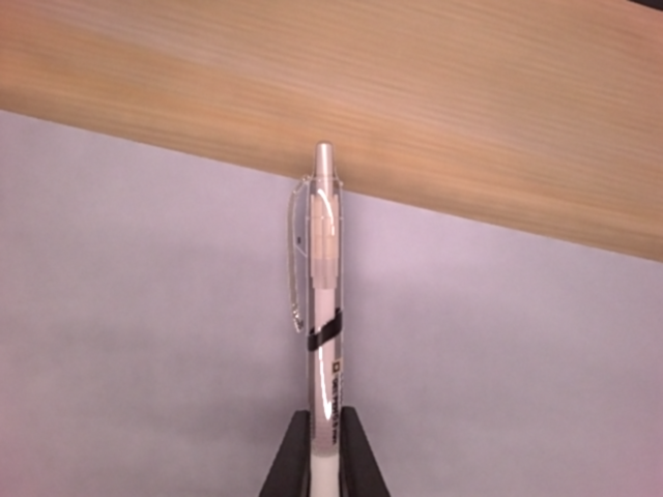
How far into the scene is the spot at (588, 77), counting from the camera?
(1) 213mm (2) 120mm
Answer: 2
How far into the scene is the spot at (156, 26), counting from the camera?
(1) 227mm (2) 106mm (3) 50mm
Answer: 2
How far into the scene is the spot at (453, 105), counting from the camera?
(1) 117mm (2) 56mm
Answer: 1
